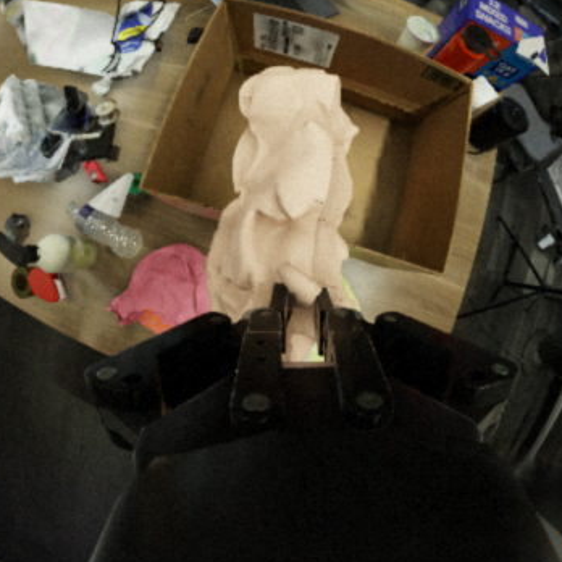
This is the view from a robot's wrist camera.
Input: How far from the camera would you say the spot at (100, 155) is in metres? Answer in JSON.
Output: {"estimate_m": 0.622}
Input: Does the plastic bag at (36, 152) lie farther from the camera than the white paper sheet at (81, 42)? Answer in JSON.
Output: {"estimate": false}
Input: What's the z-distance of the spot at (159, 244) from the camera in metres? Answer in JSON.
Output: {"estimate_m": 0.664}
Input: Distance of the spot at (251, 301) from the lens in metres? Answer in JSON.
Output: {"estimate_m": 0.176}
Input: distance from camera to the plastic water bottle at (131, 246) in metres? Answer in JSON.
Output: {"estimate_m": 0.604}
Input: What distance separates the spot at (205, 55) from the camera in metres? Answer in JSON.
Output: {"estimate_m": 0.422}
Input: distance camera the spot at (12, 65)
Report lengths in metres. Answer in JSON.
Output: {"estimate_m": 0.573}
